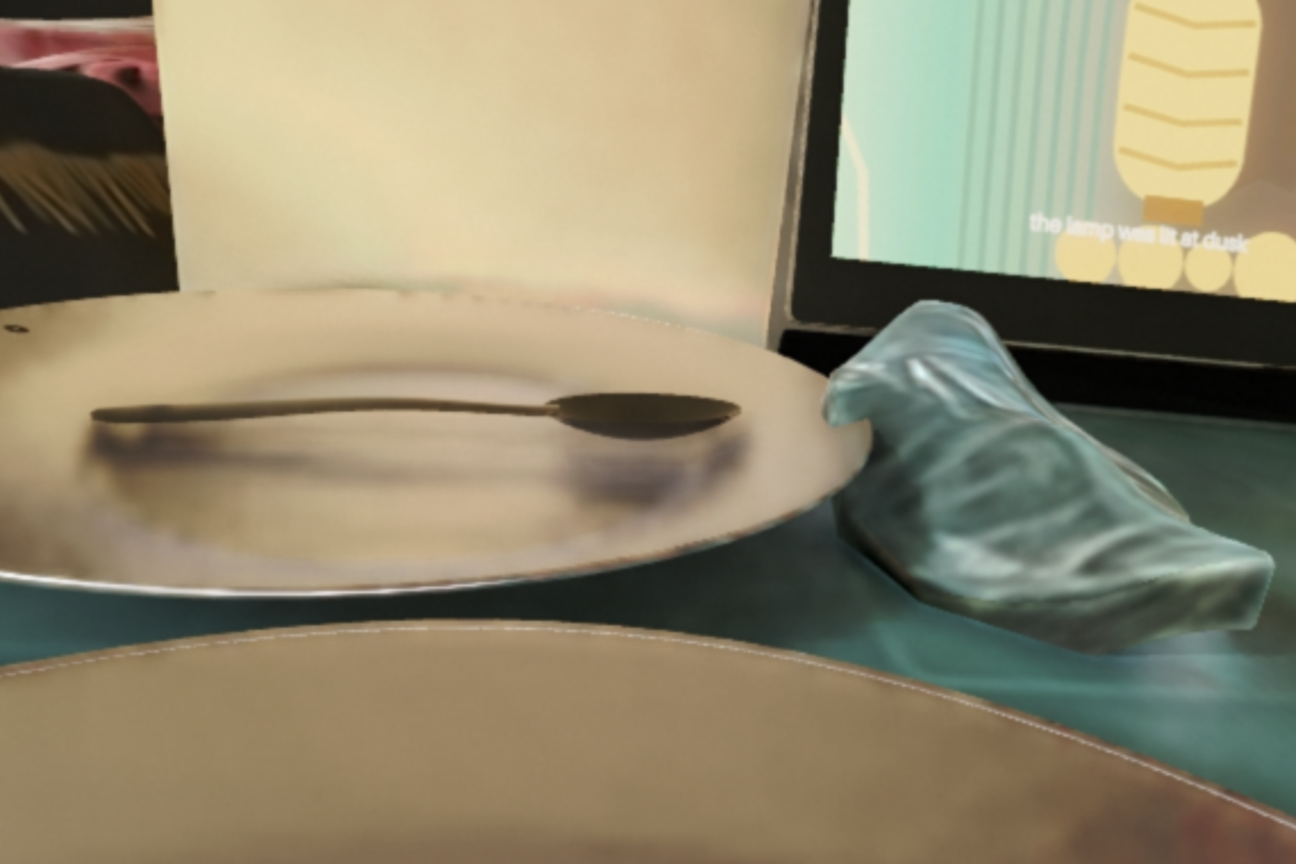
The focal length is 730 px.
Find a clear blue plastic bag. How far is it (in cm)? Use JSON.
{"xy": [937, 517], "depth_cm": 15.2}
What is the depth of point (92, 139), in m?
0.33
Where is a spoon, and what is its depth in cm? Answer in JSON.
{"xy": [590, 408], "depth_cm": 20.0}
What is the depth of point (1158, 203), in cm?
28.9
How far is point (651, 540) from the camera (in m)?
0.11
